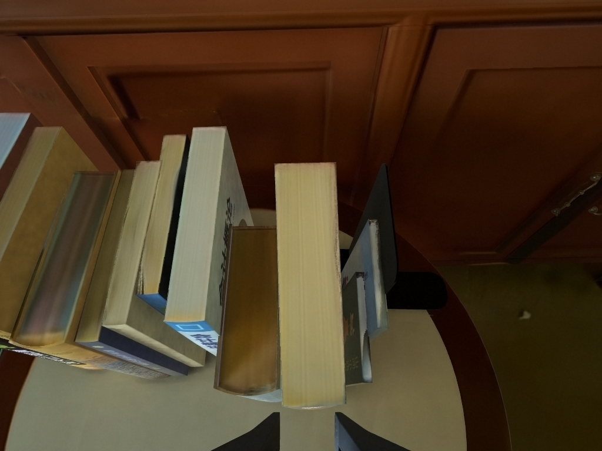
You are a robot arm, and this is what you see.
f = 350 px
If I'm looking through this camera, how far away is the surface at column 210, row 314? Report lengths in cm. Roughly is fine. 24cm
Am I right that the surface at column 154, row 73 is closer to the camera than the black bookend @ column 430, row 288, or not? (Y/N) Y
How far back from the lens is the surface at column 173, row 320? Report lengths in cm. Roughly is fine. 22cm
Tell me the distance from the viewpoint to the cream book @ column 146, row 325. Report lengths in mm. 272mm
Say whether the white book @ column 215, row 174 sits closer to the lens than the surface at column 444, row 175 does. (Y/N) Y
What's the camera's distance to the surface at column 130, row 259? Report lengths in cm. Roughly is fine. 26cm
